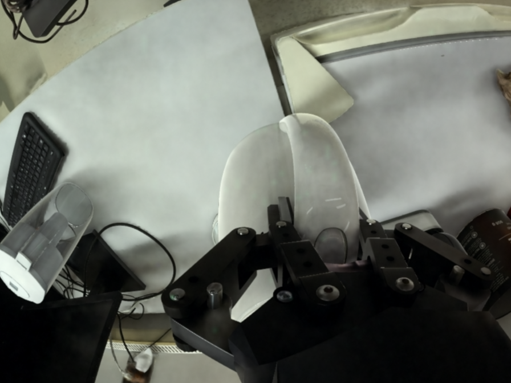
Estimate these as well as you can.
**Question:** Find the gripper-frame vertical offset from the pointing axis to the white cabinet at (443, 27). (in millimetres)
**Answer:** up by 179 mm

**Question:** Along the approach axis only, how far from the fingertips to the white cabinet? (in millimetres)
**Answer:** 141 mm

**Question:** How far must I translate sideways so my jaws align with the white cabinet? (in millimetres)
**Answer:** right by 198 mm

